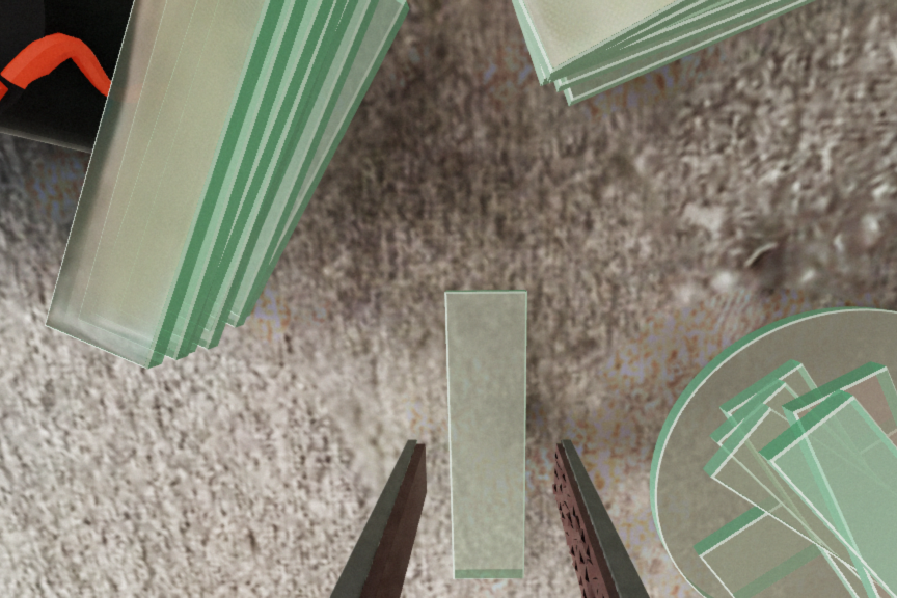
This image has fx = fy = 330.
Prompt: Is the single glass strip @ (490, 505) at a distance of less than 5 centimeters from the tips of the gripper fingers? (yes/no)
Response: Yes

